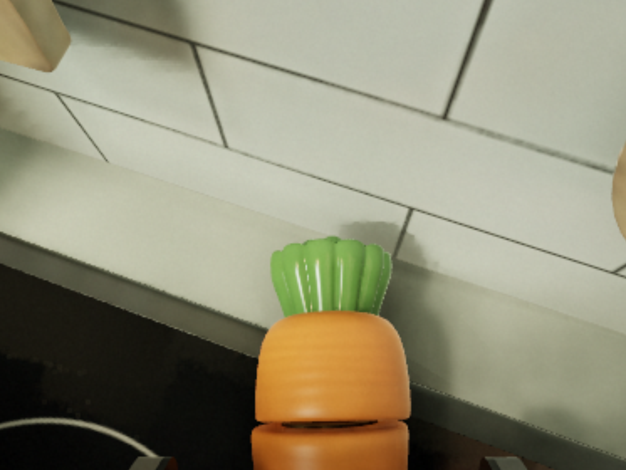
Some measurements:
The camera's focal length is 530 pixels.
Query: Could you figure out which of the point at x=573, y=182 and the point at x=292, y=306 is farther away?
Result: the point at x=292, y=306
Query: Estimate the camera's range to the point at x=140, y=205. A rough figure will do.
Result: 17 cm
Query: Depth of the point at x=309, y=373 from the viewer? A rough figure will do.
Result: 11 cm
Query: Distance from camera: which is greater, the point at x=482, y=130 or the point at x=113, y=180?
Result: the point at x=113, y=180
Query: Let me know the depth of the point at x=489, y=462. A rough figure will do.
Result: 10 cm
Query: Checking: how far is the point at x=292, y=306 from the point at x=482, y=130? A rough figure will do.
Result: 6 cm
